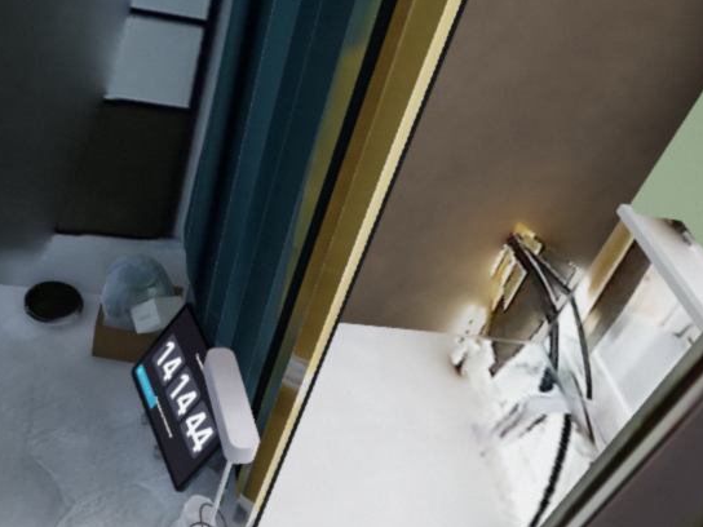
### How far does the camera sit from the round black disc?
1.41 m

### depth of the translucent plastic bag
1.31 m

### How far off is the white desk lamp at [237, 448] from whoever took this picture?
0.86 m

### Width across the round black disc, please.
0.10 m

